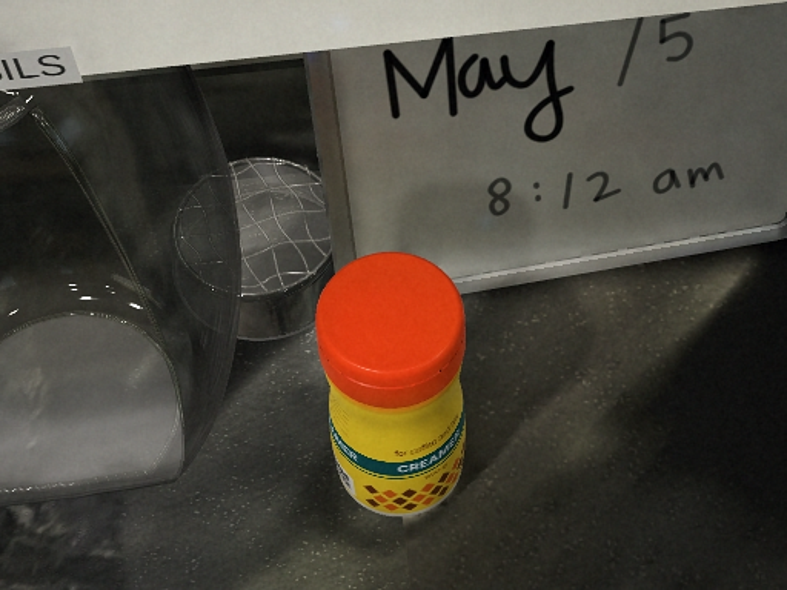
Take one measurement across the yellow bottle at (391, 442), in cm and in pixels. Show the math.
True span ≈ 7.0 cm
Edges: (332, 446), (465, 439)
Span in the image = sqrt((465 - 332)^2 + (446 - 439)^2) = 133 px
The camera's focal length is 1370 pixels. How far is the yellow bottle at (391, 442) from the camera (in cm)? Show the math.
Distance = focal length * true span / span in the image = 1370 * 7.0 / 133 = 72.1 cm
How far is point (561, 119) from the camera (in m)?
0.759
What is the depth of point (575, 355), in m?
0.812
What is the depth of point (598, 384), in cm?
80.1
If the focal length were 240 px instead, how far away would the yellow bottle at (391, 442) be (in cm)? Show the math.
Distance = focal length * true span / span in the image = 240 * 7.0 / 133 = 12.6 cm
